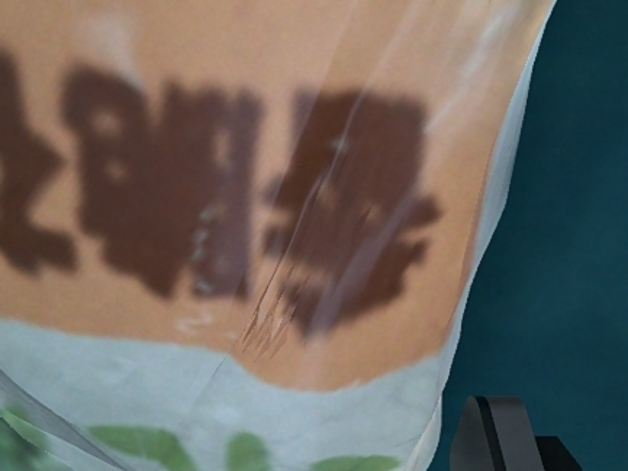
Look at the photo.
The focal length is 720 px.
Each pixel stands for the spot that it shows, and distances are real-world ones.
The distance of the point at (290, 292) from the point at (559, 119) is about 4.8 centimeters.
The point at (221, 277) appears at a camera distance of 7.1 centimeters.
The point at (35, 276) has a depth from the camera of 6.9 centimeters.
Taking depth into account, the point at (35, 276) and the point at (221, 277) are 1.8 centimeters apart.
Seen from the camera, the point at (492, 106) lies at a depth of 6.4 centimeters.
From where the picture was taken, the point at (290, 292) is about 7.2 centimeters away.
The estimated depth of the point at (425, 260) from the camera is 7.3 centimeters.
